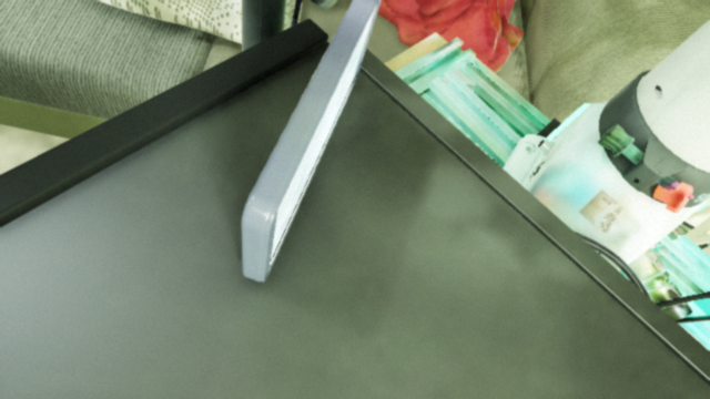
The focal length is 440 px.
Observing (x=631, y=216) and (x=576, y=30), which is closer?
(x=631, y=216)

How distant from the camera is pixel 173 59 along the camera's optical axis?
97.6cm

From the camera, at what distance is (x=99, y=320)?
0.686 ft

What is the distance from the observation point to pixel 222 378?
20.9 centimetres

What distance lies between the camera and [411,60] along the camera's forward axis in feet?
2.034

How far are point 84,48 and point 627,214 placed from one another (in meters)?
1.034

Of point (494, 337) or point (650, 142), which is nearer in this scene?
point (494, 337)

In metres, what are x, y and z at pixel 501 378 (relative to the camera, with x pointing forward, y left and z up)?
(0.238, -0.079, -0.096)

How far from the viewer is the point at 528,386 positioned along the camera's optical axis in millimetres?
239

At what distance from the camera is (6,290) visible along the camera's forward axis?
20.7cm

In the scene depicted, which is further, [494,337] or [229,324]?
[494,337]

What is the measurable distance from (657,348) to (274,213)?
250mm

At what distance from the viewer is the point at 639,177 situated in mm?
364

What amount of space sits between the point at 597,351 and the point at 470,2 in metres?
1.073

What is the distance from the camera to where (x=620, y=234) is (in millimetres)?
382

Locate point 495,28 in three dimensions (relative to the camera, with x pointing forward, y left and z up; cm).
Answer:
(115.3, -36.6, 44.6)

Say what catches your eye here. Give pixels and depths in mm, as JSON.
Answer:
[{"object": "phone", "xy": [293, 153], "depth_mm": 178}]
